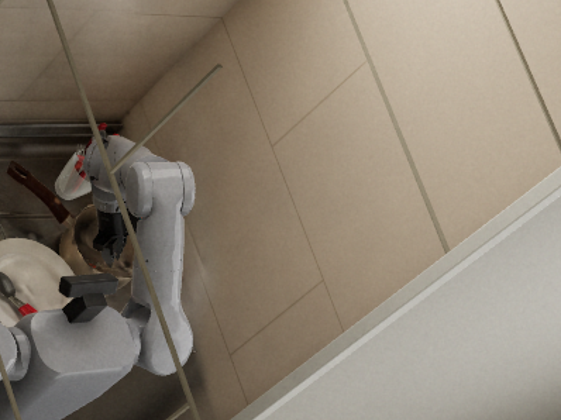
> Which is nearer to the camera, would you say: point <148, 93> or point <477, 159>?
point <477, 159>
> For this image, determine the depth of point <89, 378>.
3.85 m
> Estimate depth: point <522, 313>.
4.35 m
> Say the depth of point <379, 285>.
4.06 m
